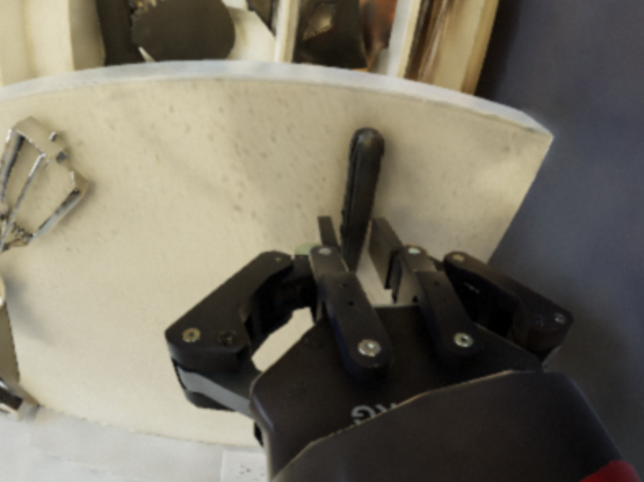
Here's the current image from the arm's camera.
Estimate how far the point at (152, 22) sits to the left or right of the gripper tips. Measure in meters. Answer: 0.145 meters left, approximately.
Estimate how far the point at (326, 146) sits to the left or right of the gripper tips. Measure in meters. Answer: 0.013 meters left, approximately.
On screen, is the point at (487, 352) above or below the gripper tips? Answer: The point at (487, 352) appears below the gripper tips in the photo.
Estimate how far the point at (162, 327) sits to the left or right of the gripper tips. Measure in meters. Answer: 0.146 meters left, approximately.
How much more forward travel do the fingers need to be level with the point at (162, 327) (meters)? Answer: 0.053 meters along the approach axis.
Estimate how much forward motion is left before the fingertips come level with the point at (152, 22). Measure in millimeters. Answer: The point at (152, 22) is 122 millimeters ahead.
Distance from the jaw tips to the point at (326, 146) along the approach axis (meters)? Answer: 0.008 meters ahead.
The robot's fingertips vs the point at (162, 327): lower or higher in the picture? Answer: In the picture, the robot's fingertips appear higher than the point at (162, 327).
